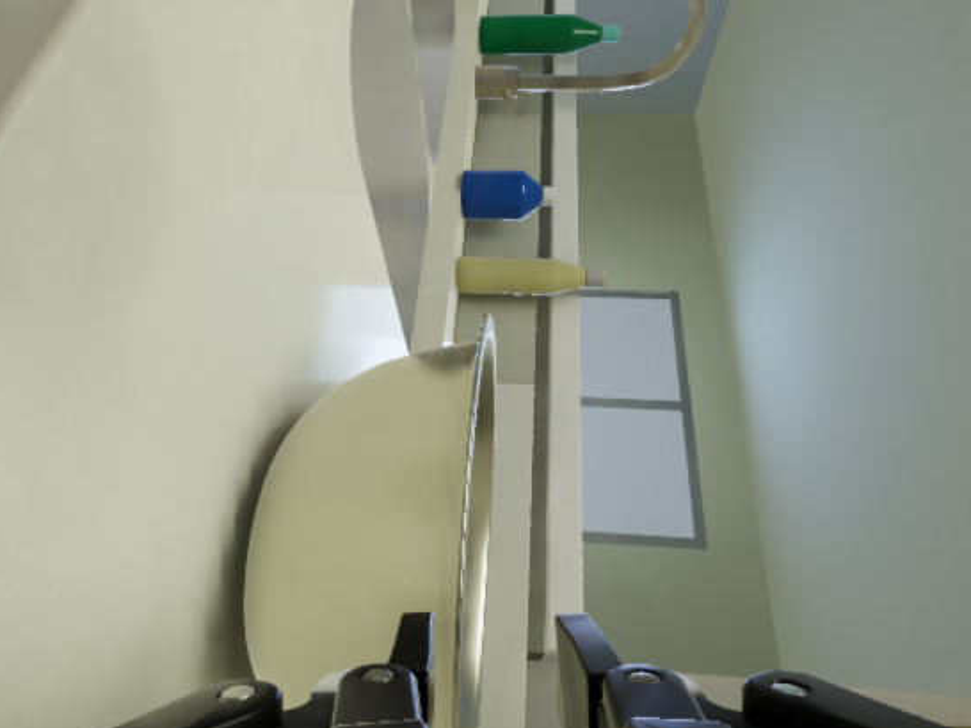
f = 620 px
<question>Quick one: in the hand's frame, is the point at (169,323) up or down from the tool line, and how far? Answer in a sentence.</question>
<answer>For the arm to point straight at the point at (169,323), its up/down shift in the gripper's own frame is 78 mm up.</answer>
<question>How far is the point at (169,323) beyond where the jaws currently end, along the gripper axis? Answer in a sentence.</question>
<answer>The gripper's remaining advance to be level with the point at (169,323) is 18 mm.</answer>
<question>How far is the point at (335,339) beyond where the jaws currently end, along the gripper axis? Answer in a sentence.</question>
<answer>The gripper's remaining advance to be level with the point at (335,339) is 160 mm.</answer>
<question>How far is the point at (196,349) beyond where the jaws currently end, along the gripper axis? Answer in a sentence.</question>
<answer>The gripper's remaining advance to be level with the point at (196,349) is 32 mm.</answer>
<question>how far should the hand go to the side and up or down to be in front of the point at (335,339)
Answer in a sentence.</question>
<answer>Aiming the tool tip at the point at (335,339) without moving forward requires 69 mm left and 96 mm up.</answer>
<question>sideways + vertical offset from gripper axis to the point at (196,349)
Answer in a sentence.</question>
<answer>The in-plane displacement from the gripper axis to the point at (196,349) amounts to 82 mm left and 73 mm up.</answer>
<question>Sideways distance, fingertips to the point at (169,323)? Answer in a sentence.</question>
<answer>Relative to the jaws, the side-to-side position of the point at (169,323) is 83 mm left.</answer>
